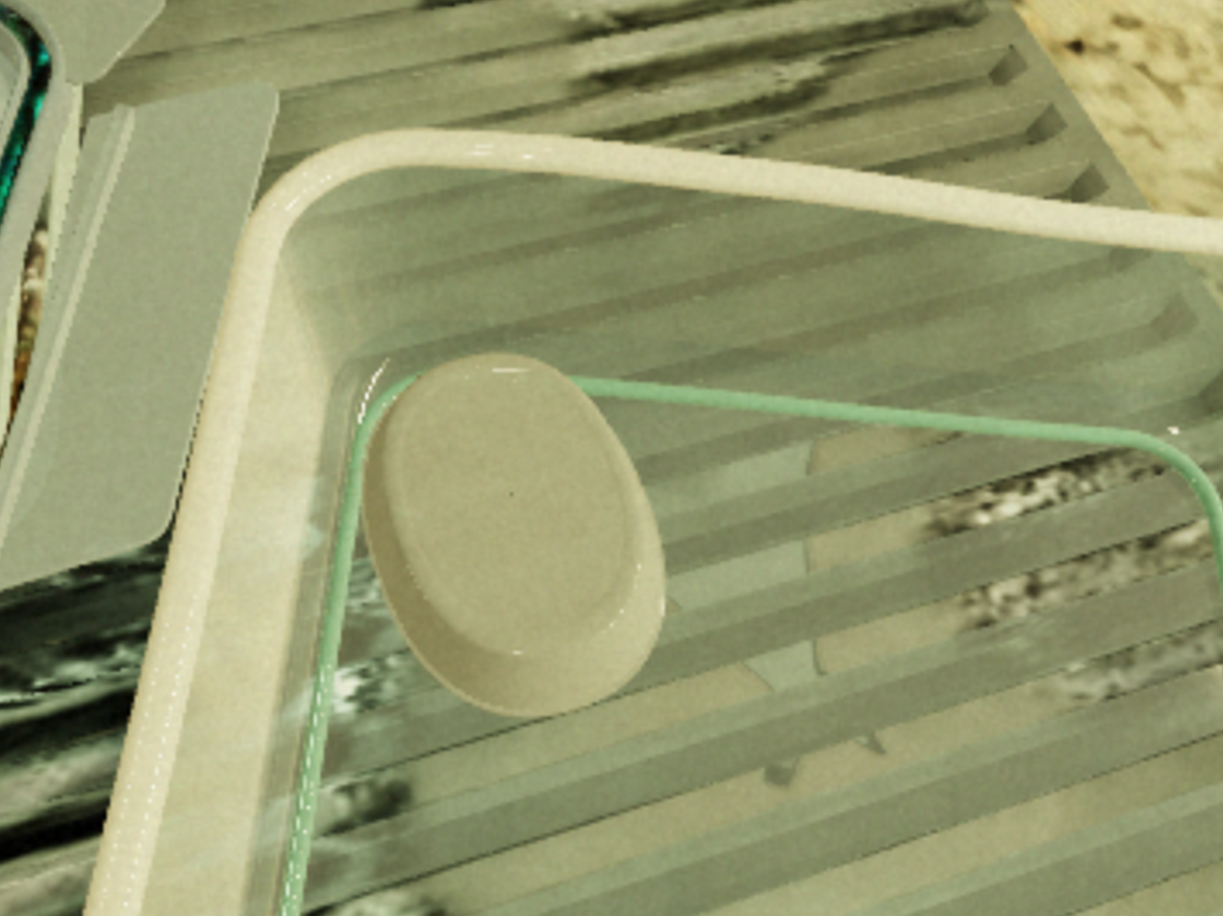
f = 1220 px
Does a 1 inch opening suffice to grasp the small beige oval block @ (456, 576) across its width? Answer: No
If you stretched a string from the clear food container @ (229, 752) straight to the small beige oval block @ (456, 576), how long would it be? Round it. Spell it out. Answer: Two inches
